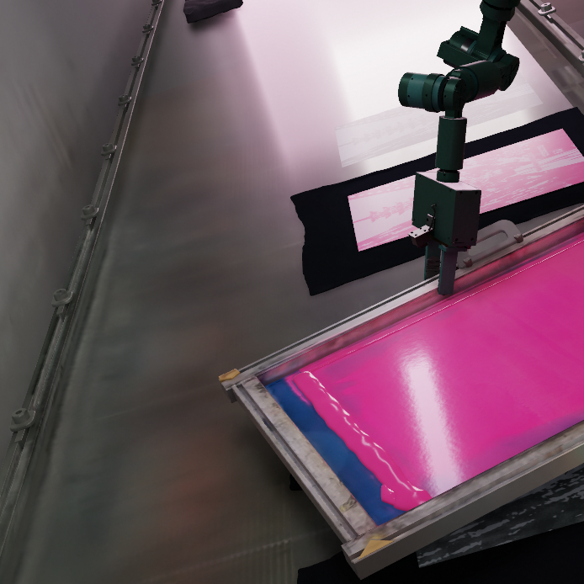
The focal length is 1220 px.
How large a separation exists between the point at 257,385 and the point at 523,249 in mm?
491

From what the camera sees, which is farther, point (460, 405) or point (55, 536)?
point (55, 536)

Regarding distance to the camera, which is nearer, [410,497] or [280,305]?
[410,497]

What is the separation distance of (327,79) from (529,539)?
228.4cm

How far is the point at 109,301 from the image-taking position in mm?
2611

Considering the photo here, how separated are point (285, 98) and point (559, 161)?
121.5 centimetres

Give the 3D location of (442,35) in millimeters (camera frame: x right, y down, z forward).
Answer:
(441, -752, 3592)

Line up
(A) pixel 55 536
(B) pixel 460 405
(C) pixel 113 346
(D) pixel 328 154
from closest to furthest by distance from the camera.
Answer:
(B) pixel 460 405
(A) pixel 55 536
(C) pixel 113 346
(D) pixel 328 154

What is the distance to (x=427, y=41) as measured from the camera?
3588 mm

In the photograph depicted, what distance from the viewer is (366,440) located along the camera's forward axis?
1649 mm

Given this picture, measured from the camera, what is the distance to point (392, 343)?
1.871 m

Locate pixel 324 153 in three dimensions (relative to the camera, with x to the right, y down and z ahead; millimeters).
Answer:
(80, -340, 3009)

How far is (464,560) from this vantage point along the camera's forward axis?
149.5 cm

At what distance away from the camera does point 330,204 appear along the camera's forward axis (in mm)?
2694

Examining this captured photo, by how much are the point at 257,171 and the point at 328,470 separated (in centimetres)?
157.1

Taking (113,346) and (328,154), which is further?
(328,154)

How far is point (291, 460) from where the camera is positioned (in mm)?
1630

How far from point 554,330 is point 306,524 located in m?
0.454

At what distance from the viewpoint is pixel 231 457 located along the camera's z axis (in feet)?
6.212

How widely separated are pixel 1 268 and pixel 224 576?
4.833 feet

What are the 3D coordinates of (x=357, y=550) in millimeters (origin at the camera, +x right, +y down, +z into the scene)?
(76, 302, 1410)

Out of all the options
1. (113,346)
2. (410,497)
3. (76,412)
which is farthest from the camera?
(113,346)

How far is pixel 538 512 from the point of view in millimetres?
1532
